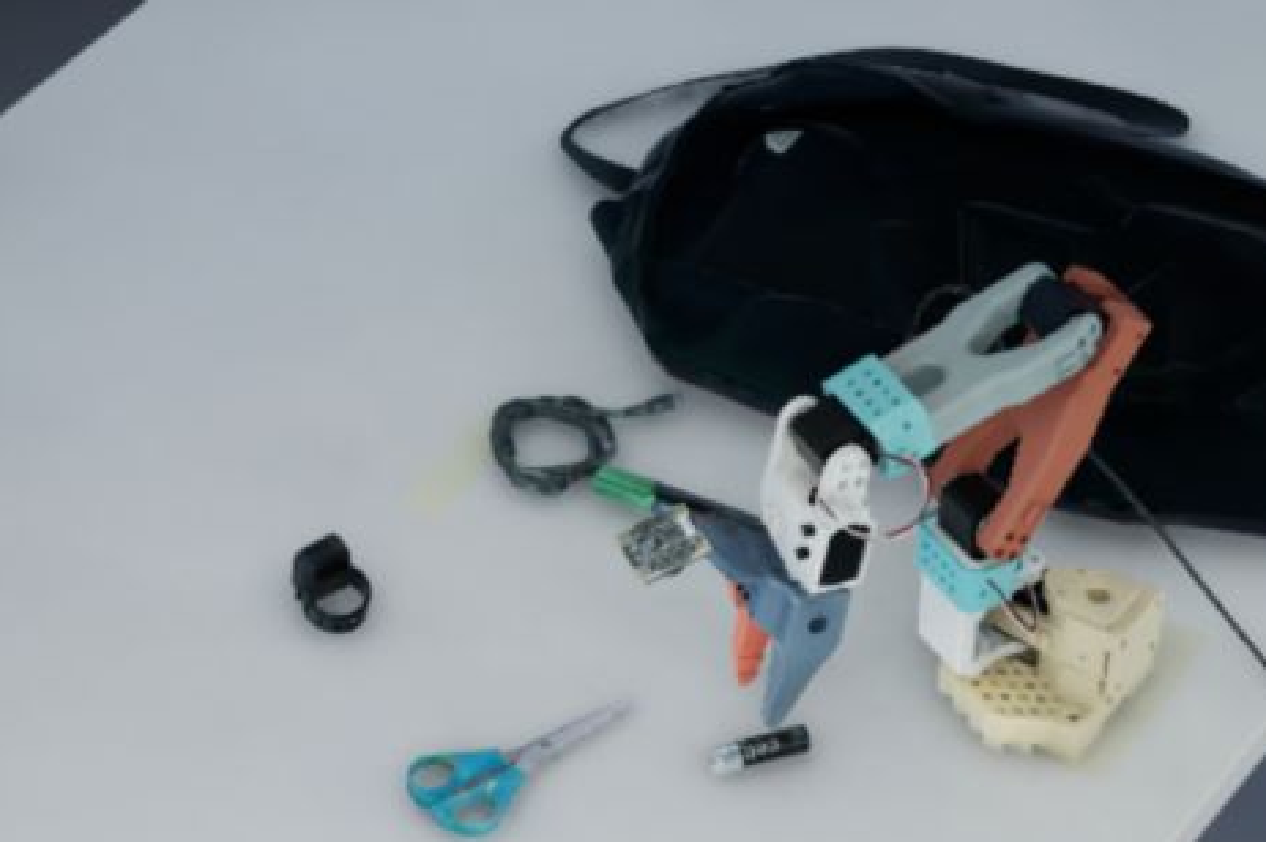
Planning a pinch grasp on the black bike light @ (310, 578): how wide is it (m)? It's about 0.04 m across.
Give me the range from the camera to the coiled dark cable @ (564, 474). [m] Somewhere near 2.70 m.
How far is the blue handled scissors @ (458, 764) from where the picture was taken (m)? The depth is 2.53 m.
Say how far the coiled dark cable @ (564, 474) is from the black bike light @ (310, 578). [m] Approximately 0.17 m.
